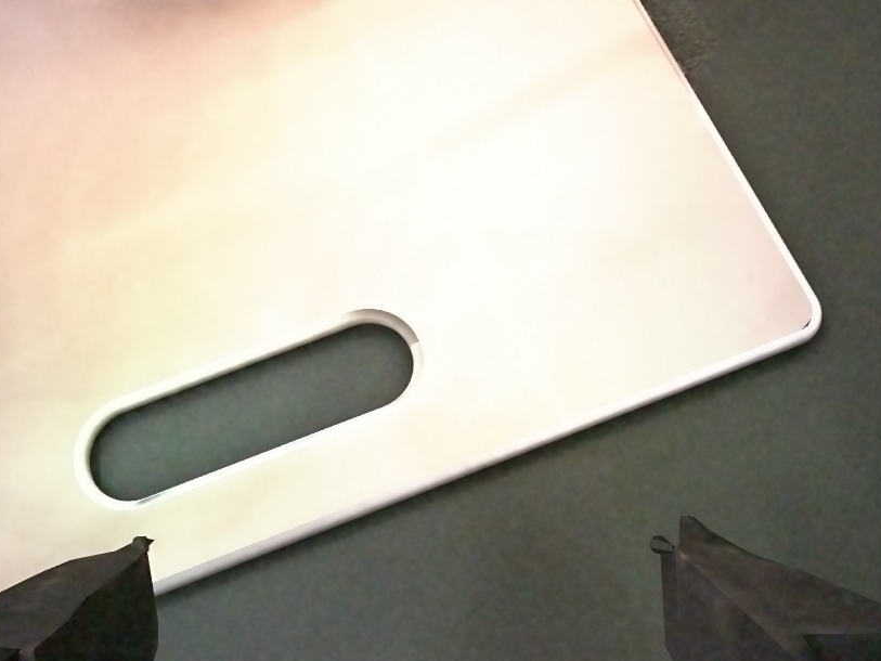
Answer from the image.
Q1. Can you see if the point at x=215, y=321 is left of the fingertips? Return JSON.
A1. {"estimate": true}

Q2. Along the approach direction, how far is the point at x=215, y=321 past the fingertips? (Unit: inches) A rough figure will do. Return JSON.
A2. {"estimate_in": 5}

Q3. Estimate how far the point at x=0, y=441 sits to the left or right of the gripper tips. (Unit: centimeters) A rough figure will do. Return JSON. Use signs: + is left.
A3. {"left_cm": 10}

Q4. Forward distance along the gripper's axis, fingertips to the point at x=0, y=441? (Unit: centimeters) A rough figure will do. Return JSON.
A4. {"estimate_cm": 11}

